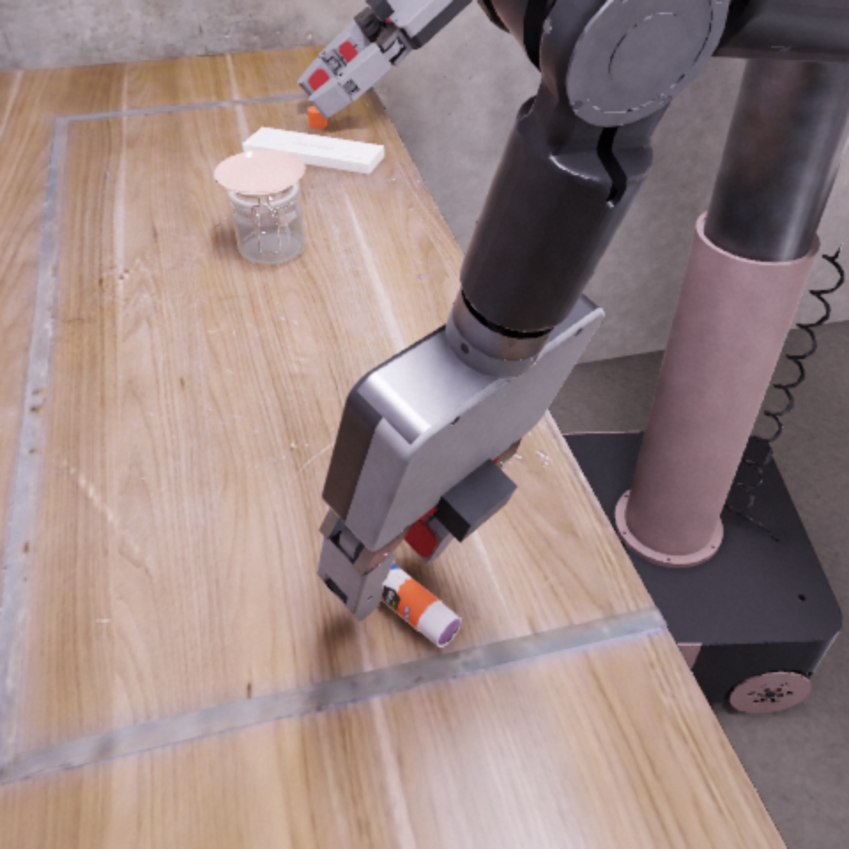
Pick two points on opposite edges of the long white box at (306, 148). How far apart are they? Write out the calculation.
True size: about 19.7 cm
Endpoints: (246, 139), (381, 160)
Apparent size = sqrt((381 - 246)^2 + (160 - 139)^2) = 137 px
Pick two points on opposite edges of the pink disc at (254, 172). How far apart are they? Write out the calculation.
True size: about 9.9 cm
Endpoints: (214, 172), (304, 172)
Apparent size = 304 - 214 = 90 px
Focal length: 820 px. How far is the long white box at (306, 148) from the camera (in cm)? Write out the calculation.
Depth = focal length * true size / apparent size = 820 * 19.7 / 137 = 117.9 cm
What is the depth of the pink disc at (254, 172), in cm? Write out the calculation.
Depth = focal length * true size / apparent size = 820 * 9.9 / 90 = 90.2 cm
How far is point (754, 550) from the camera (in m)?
1.436
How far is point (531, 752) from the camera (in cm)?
53.0
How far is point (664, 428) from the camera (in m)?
1.258
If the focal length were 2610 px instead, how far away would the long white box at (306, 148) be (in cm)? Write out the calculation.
Depth = focal length * true size / apparent size = 2610 * 19.7 / 137 = 375.3 cm
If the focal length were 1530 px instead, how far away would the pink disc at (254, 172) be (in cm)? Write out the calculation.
Depth = focal length * true size / apparent size = 1530 * 9.9 / 90 = 168.3 cm
